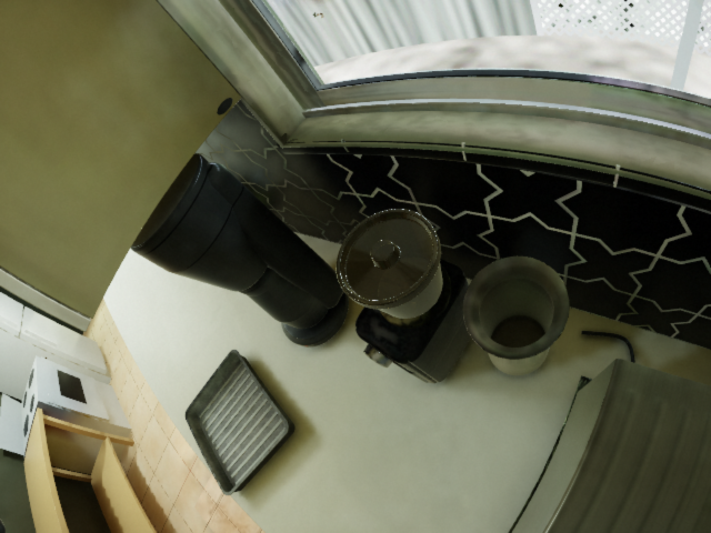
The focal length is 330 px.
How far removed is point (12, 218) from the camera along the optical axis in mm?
209

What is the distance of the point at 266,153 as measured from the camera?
1.739 feet

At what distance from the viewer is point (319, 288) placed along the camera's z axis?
1.998ft

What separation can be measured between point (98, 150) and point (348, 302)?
1.745 feet

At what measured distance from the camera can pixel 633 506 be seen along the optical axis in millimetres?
147

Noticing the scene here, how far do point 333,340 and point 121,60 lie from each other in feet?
1.97

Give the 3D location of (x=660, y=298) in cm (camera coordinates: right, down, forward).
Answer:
(40.2, 4.2, 30.6)

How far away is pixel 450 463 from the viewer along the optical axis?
1.474 ft

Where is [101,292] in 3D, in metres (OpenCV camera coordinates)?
(-0.298, 0.031, 0.311)

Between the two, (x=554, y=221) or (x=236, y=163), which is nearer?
(x=554, y=221)

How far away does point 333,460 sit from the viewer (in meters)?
0.54

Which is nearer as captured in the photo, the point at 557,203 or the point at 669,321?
the point at 557,203

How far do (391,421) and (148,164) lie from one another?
53.3 centimetres

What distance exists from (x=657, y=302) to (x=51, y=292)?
750mm

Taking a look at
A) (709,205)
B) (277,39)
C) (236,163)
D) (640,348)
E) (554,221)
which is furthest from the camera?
(236,163)

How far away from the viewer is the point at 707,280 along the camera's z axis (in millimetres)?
225

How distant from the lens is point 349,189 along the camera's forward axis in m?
0.51
